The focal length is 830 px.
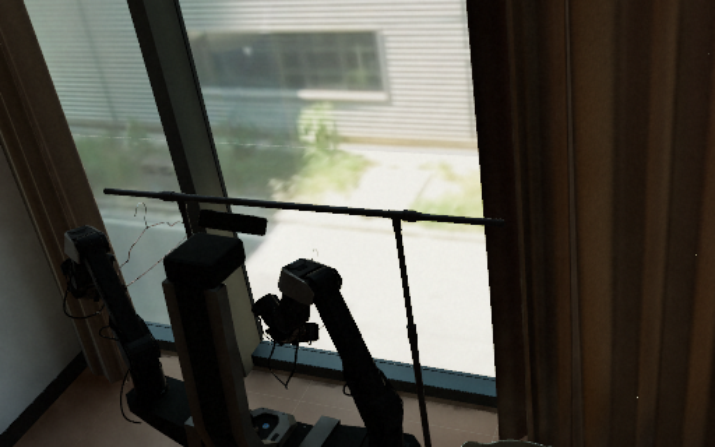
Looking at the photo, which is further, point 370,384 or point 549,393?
point 549,393

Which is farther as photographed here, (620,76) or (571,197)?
(571,197)

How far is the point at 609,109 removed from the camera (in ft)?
7.094

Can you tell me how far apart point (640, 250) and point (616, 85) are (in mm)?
462

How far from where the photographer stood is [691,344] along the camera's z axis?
236.9 cm

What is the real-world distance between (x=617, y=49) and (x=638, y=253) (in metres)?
0.567

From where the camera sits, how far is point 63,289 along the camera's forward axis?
3.322 metres

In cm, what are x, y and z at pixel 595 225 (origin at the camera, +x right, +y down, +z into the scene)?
(65.9, 0.6, 230.1)

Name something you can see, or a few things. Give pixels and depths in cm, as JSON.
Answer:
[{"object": "clothes rack", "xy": [182, 199], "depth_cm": 242.8}]

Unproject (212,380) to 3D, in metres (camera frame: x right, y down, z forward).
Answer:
(-0.308, 0.335, 1.771)

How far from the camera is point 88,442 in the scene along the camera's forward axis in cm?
321.2

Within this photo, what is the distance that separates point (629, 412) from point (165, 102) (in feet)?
5.916

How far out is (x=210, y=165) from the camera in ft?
9.929

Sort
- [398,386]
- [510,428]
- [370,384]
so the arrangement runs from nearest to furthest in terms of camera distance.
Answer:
[370,384], [510,428], [398,386]

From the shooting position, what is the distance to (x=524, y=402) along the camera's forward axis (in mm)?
2838

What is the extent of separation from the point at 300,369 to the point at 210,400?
156.8cm

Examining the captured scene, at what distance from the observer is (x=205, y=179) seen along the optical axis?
3009mm

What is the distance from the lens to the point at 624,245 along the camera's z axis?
2.334 metres
